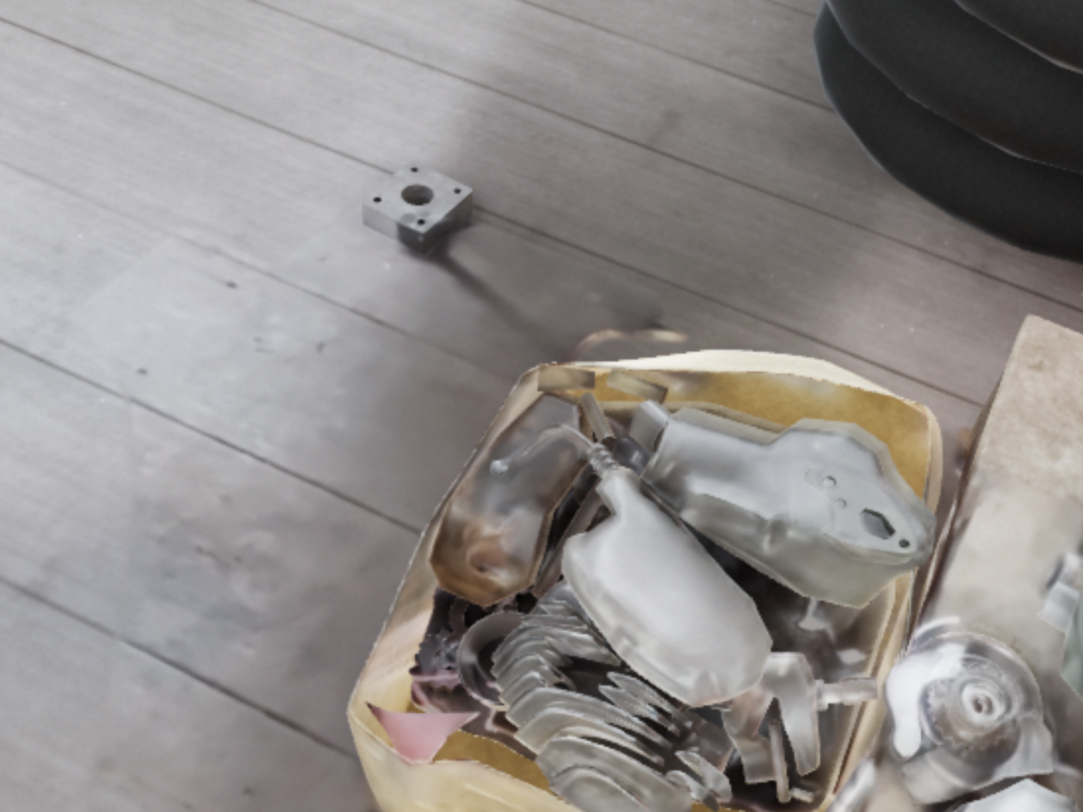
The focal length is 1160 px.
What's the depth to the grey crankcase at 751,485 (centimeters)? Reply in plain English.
The camera is 65.7 cm from the grey crankcase at 751,485.
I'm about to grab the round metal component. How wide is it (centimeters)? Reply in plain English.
Approximately 8.4 cm.
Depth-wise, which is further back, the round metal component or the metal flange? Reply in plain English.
The metal flange is deeper.
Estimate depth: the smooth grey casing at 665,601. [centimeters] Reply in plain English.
It's about 56.8 cm away.
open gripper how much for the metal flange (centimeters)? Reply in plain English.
Just about 7.5 cm.
